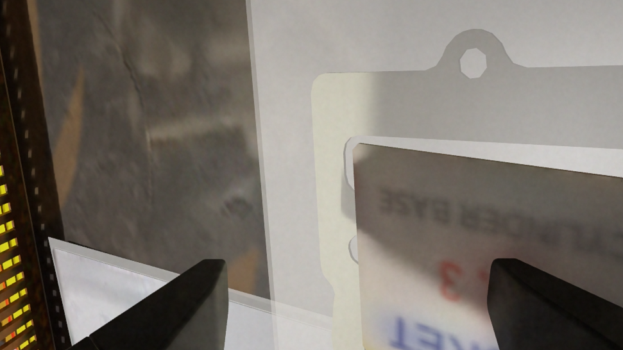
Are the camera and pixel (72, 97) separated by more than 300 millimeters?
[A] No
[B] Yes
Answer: [A]
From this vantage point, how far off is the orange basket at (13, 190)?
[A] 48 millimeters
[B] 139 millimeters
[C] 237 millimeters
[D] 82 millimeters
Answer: [C]
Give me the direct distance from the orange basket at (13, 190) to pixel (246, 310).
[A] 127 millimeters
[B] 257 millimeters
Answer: [A]
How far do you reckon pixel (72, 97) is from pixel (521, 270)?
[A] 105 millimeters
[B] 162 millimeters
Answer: [B]
